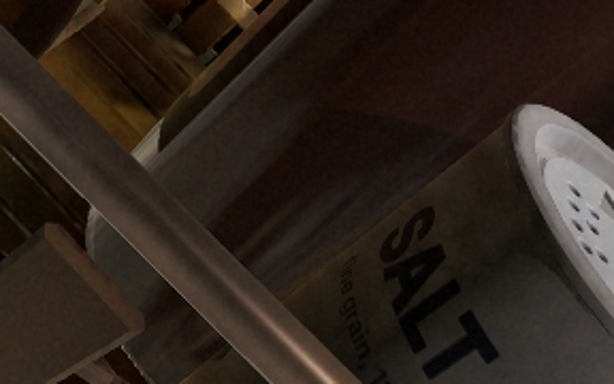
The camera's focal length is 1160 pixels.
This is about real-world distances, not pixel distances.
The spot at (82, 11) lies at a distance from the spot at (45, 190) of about 6 centimetres.
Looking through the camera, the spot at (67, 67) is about 26 centimetres away.
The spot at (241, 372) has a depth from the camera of 14 centimetres.
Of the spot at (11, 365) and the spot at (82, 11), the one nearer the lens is the spot at (11, 365).
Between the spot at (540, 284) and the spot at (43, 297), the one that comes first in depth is the spot at (43, 297).
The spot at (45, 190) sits 23 centimetres from the camera.
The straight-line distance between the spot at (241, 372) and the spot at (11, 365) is 6 centimetres.
